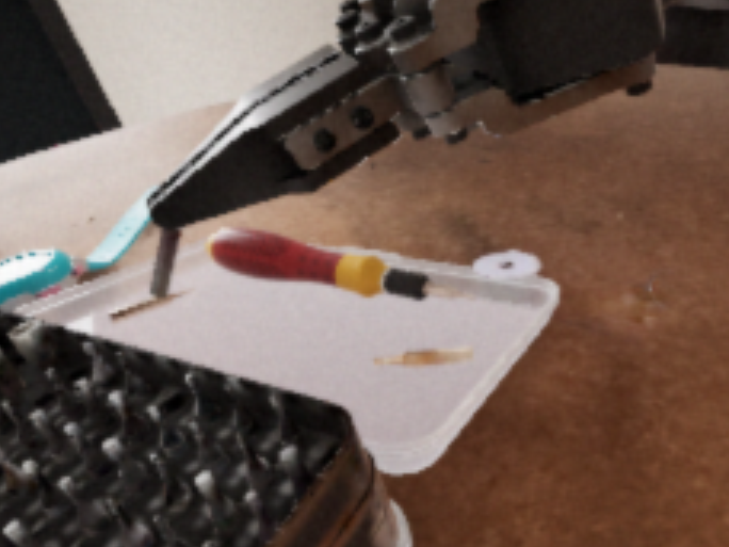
- how much further is the surface at (541, 404) than the surface at (107, 535) from the cam
Measure in cm. Digits only.
= 4.4
- The surface at (621, 519) — depth? Measure in cm. Digits only.
= 12.6
- Tell me the distance from the viewpoint to the surface at (545, 465). Measure in cm. Digits only.
= 14.5
